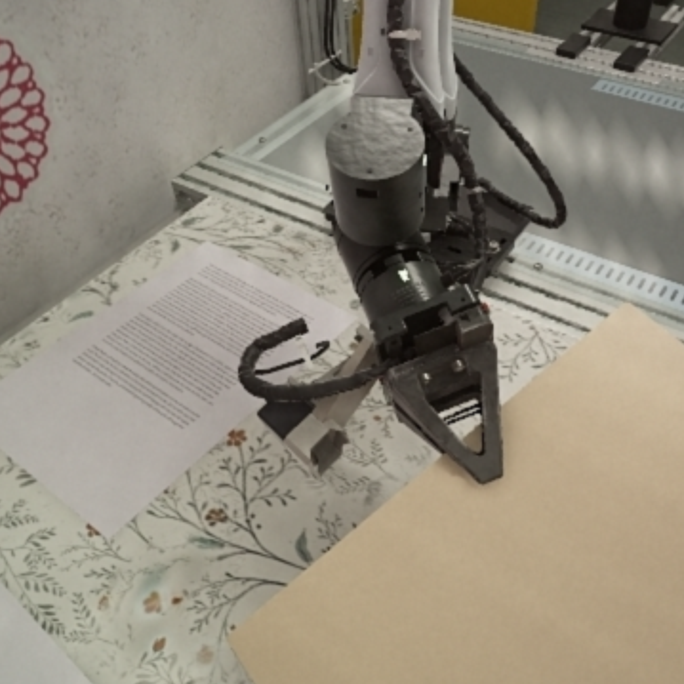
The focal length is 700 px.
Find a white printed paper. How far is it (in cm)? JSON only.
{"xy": [141, 431], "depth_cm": 58.7}
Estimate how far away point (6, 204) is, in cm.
67.8
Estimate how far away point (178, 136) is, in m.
0.829
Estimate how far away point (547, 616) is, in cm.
36.1
